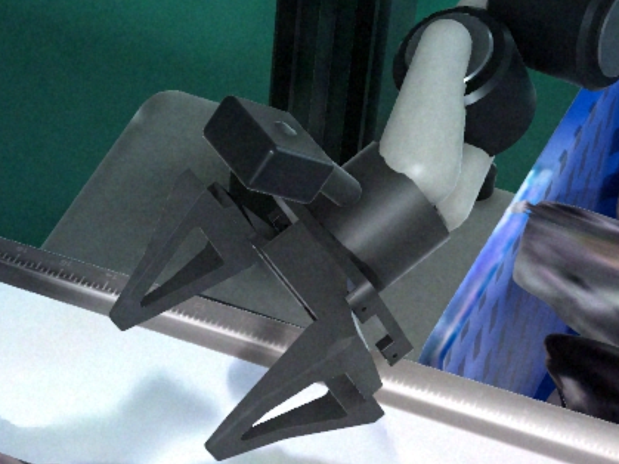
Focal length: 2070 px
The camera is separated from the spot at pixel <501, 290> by 1.3 metres.
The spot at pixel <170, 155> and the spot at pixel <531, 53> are 1.1 metres apart.
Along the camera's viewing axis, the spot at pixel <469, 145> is 1.0 metres out.
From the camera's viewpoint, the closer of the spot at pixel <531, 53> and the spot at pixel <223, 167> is the spot at pixel <531, 53>.
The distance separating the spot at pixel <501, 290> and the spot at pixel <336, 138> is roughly 0.5 metres.
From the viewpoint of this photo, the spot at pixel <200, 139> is 2.0 metres away.
